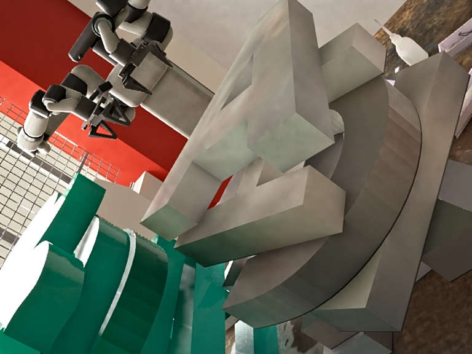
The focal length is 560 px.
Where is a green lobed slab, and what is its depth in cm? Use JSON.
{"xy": [34, 328], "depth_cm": 53.1}
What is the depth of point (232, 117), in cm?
67.8
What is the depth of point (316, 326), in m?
0.671
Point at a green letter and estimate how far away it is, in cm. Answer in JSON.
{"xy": [125, 324], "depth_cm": 64.4}
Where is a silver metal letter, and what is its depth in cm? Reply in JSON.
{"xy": [245, 125], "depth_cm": 63.7}
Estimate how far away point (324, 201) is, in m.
0.534
